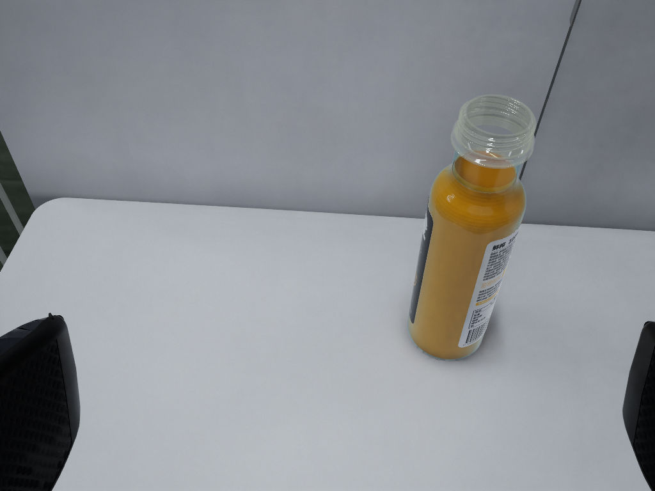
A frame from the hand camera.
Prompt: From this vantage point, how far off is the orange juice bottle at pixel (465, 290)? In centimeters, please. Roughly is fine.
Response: 37 cm, roughly.

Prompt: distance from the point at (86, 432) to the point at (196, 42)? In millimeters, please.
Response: The distance is about 261 mm.

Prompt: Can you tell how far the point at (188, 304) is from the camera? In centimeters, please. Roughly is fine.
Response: Depth: 46 cm.

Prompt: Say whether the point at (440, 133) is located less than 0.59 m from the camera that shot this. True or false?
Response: true

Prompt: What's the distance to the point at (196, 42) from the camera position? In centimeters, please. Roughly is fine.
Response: I'd estimate 42 cm.

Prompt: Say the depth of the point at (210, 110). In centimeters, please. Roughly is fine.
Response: Roughly 46 cm.

